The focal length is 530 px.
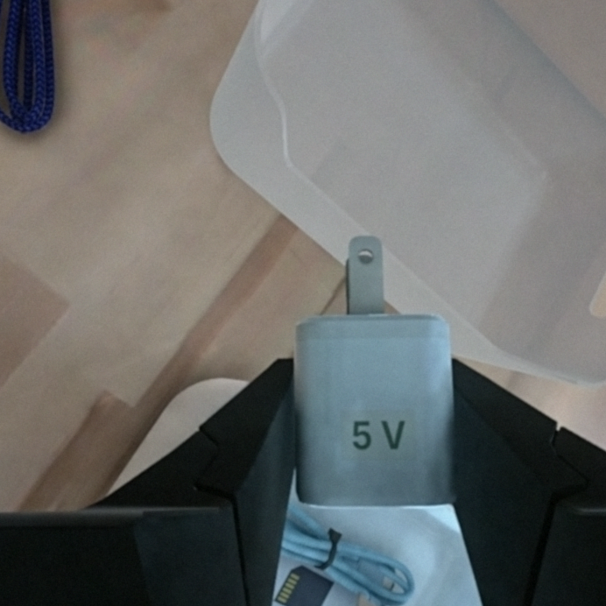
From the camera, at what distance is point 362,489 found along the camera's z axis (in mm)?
83

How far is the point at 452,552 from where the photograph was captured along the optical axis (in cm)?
27.4

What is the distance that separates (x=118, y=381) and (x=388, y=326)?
0.15m

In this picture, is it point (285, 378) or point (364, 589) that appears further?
point (364, 589)

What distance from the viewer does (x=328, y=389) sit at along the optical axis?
0.09 m

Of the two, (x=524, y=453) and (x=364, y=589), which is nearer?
(x=524, y=453)

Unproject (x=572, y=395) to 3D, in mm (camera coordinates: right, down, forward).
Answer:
(166, 57, 322)

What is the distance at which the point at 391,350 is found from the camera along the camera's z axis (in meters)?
0.09

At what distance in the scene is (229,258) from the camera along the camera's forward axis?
0.23 metres

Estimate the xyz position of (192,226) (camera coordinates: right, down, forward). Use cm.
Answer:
(-4.7, -3.2, 22.3)

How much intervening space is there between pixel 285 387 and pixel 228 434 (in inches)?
0.80

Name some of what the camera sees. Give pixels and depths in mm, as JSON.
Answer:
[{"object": "small white block", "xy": [373, 419], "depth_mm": 85}, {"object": "blue bundled cord", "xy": [33, 48], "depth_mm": 190}]

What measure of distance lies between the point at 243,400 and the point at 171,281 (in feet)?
0.46

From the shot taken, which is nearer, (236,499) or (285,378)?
(236,499)

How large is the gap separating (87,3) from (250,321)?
0.14 meters

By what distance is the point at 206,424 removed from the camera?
0.264 feet

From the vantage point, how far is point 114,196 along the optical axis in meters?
0.21

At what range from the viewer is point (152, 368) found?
216 mm
